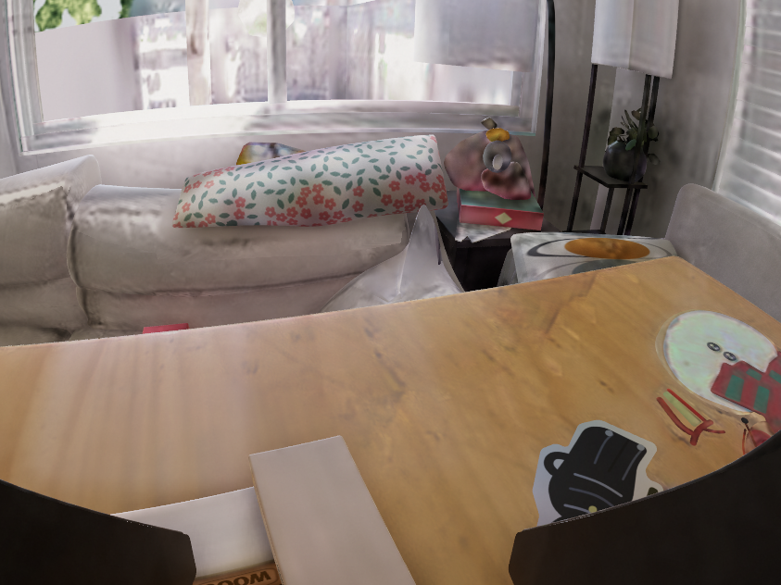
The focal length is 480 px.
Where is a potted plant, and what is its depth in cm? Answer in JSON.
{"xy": [620, 168], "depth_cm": 145.8}
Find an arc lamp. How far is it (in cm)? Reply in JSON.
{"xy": [451, 34], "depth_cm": 111.3}
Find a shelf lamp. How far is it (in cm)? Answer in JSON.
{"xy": [621, 32], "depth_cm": 125.9}
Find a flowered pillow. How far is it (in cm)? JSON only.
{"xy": [375, 170], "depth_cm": 118.6}
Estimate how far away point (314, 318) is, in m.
0.217
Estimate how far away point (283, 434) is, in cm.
15.3
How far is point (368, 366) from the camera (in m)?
0.187
